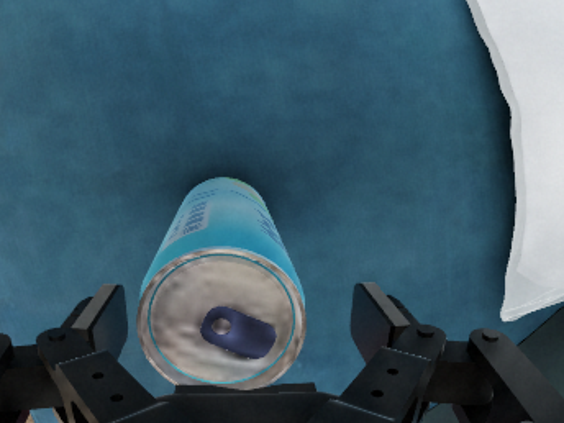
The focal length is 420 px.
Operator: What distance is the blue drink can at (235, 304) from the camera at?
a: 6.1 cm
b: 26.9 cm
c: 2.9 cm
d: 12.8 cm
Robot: d
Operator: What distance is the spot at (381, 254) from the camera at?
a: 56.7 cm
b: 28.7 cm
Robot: b
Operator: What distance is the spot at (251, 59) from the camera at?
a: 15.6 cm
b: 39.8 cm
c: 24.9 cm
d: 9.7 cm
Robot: c
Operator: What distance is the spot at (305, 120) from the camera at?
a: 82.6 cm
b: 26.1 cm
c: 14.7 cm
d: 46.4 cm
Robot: b
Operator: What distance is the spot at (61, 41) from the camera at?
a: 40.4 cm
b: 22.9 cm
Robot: b
